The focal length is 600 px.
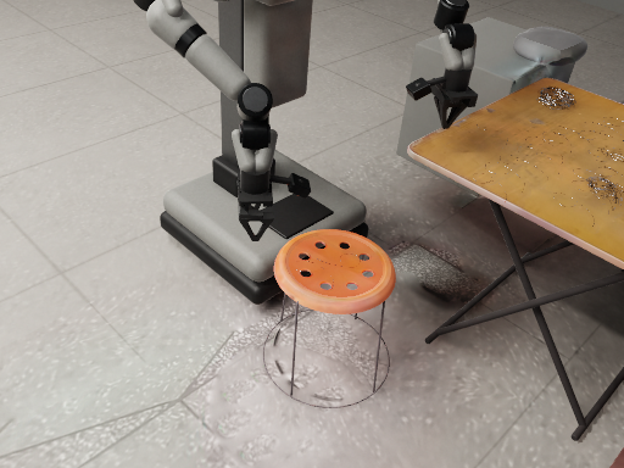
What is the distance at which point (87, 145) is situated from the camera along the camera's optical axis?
238.2cm

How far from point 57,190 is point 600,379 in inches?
72.49

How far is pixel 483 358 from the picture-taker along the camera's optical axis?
5.438ft

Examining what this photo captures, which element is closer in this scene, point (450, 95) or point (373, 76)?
point (450, 95)

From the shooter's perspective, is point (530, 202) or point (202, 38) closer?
point (202, 38)

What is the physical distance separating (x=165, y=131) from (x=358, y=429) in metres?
1.566

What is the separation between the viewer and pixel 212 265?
69.94 inches

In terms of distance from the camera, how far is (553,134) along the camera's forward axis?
58.50 inches

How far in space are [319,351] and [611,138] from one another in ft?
3.030

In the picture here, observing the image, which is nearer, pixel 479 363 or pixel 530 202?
pixel 530 202

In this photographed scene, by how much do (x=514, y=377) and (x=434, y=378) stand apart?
0.221 meters

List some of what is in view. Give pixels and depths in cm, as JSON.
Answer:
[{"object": "orange stool", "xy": [361, 300], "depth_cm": 133.4}]

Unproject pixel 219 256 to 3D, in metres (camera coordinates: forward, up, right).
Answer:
(1.761, -0.066, -0.269)

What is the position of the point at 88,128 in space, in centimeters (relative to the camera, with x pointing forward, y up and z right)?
(248.5, 43.6, -92.4)

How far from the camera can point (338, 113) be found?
273.6 centimetres

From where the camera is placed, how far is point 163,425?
1432 millimetres

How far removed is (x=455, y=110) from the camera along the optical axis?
4.463ft

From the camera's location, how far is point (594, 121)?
156.0 cm
